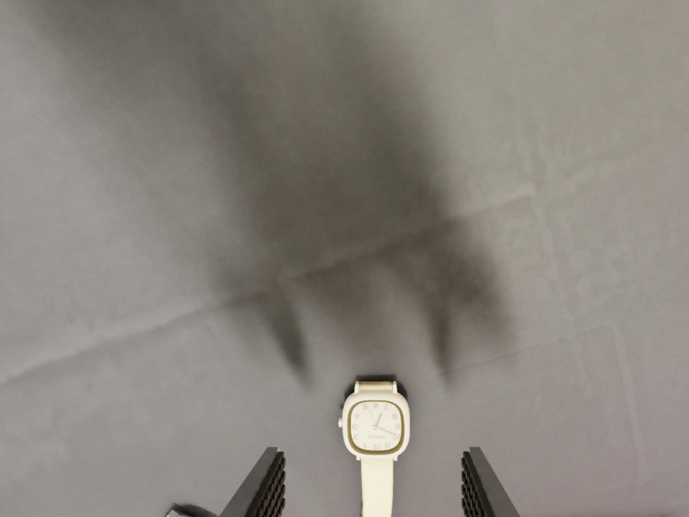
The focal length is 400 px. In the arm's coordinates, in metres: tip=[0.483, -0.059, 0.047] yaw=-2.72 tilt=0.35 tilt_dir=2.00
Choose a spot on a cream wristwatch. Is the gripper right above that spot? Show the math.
Cream wristwatch: pixel (372, 441)
Where the gripper would land: (376, 369)
Error right in the picture ≈ -0.002 m
Error up in the picture ≈ -0.029 m
Picture right, in the arm's axes = (cos(yaw), sin(yaw)) = (cos(-2.72), sin(-2.72)) = (-0.912, -0.409)
Picture up, in the arm's axes = (-sin(yaw), cos(yaw)) = (0.409, -0.912)
Move = error right × picture right + error up × picture up = -0.002 × (-0.912, -0.409) + (-0.029) × (0.409, -0.912) = (-0.010, 0.027) m
New position = tip + move = (0.483, -0.059) + (-0.010, 0.027) = (0.473, -0.032) m
Length of the move = √((-0.010)² + 0.027²) = 0.029 m
Lined up (within 0.02 m)? 0.029 ≥ 0.02, so no
